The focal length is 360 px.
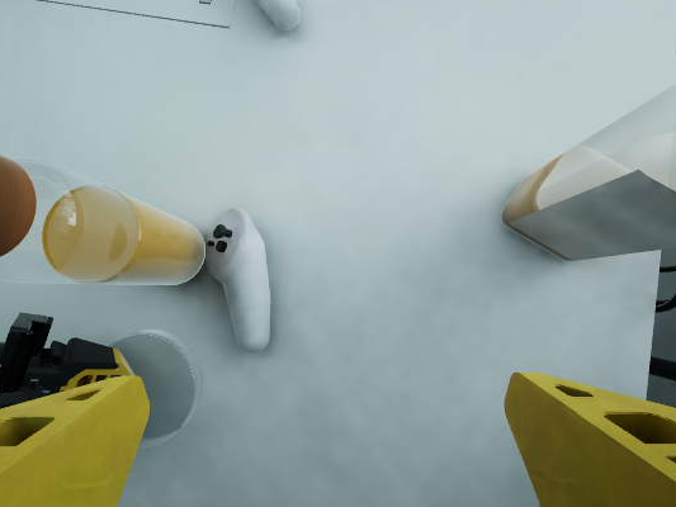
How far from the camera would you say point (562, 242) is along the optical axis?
312 millimetres

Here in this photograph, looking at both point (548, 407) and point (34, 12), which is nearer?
point (548, 407)

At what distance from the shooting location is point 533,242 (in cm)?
35.0

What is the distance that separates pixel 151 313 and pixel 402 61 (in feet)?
1.171

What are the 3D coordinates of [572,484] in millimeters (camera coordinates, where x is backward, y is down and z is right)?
(-73, 46, 46)

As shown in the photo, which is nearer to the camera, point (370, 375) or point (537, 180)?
point (537, 180)

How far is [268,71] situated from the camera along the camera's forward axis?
36.4 cm

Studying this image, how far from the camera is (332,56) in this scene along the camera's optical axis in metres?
0.367

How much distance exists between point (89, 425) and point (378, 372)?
0.292m

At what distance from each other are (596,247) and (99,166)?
458 millimetres

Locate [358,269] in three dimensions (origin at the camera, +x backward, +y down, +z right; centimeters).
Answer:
(-34.7, 1.5, 1.9)

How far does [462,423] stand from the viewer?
1.099 feet

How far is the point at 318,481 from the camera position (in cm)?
32.8

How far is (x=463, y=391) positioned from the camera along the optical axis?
1.108ft

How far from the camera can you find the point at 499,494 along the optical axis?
330mm

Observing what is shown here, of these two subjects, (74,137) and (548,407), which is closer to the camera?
(548,407)

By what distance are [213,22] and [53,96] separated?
18.6 cm
